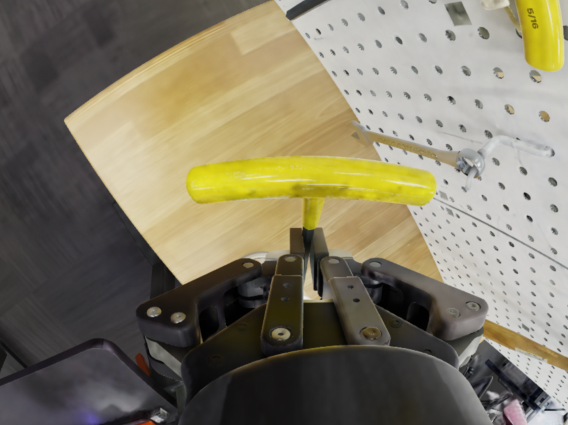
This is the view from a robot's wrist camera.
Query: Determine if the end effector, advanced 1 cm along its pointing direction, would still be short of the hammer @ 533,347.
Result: yes
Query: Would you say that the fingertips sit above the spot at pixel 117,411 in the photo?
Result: yes
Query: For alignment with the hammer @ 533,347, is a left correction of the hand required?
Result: no
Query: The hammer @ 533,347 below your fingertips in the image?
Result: yes
